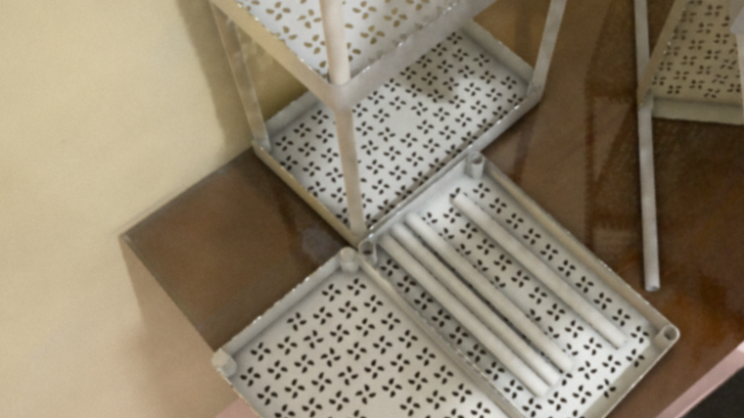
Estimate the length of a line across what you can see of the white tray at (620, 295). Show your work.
Actual size: about 33.2 cm
Opposite edges: (422, 192), (621, 399)
Size in pixels = sqrt((621 - 422)^2 + (399 - 192)^2) = 287 px
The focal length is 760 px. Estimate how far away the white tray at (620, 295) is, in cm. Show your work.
Depth = focal length * actual size / size in pixels = 760 * 33.2 / 287 = 87.9 cm
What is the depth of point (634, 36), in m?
1.05
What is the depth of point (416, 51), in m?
0.66
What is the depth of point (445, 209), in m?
0.91
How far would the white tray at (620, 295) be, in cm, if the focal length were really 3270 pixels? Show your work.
Depth = focal length * actual size / size in pixels = 3270 * 33.2 / 287 = 378.3 cm
